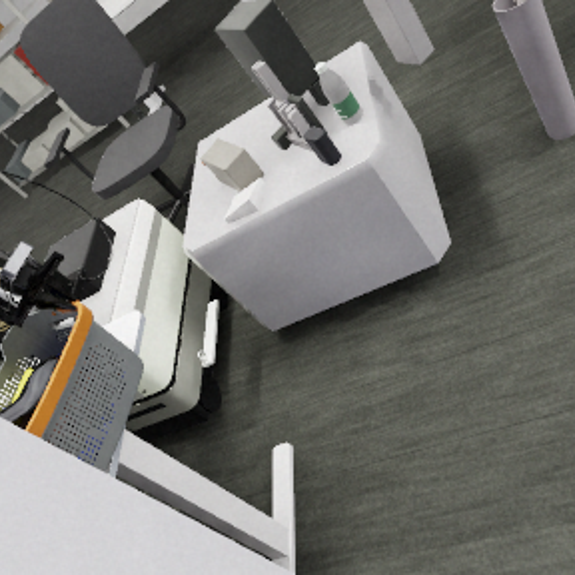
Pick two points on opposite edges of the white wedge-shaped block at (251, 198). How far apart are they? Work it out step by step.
Actual size ≈ 15.6 cm
Endpoints: (224, 219), (267, 188)
Apparent size = √((267 - 224)² + (219 - 188)²) = 53 px
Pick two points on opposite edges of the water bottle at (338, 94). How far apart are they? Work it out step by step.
Actual size ≈ 19.4 cm
Endpoints: (318, 64), (356, 121)
Apparent size = √((356 - 318)² + (121 - 64)²) = 69 px
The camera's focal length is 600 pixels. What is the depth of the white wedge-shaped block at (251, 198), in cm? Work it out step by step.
Depth = focal length · actual size / apparent size = 600 · 15.6 / 53 = 176.6 cm
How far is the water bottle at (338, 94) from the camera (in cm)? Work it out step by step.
Depth = focal length · actual size / apparent size = 600 · 19.4 / 69 = 168.7 cm
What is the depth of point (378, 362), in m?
1.83
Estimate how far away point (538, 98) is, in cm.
181.8
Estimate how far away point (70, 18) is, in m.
2.65
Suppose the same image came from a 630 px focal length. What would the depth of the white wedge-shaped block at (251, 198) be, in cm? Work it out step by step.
Depth = focal length · actual size / apparent size = 630 · 15.6 / 53 = 185.4 cm
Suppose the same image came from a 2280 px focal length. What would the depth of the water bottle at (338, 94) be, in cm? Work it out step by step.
Depth = focal length · actual size / apparent size = 2280 · 19.4 / 69 = 641.0 cm
